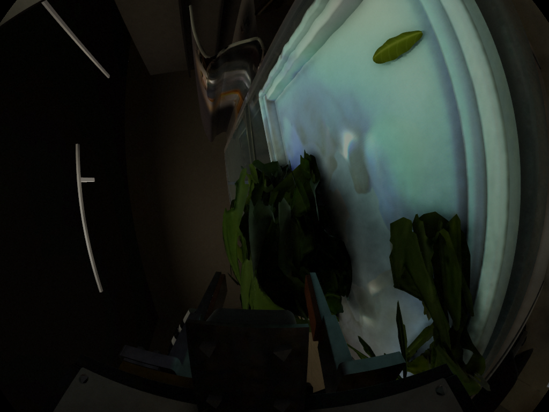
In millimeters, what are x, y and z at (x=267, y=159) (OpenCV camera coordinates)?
(-26, -168, 813)

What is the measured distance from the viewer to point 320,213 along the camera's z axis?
335mm

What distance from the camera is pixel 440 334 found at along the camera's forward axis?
0.370 feet

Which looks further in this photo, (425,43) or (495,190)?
(425,43)

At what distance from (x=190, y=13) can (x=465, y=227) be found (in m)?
1.204

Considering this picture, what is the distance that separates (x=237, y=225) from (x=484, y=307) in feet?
0.759

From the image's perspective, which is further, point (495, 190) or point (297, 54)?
point (297, 54)

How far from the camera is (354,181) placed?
0.262 metres

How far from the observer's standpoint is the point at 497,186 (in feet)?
0.255

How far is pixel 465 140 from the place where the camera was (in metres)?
0.098

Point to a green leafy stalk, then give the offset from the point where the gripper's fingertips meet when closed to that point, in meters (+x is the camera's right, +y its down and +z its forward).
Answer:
(442,245), offset (0.119, -0.026, -0.025)

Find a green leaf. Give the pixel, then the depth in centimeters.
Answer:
(381, 56), 14.9 centimeters

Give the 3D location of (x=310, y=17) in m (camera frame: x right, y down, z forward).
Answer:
(0.041, -0.216, 0.197)

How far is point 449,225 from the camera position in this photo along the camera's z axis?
11.5 centimetres

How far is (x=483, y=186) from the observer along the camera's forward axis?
3.62 inches

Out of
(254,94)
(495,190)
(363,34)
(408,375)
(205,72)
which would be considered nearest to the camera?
(495,190)

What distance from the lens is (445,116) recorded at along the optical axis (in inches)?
4.79

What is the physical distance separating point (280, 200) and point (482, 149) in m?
0.284

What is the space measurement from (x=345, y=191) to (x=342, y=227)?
0.192 ft
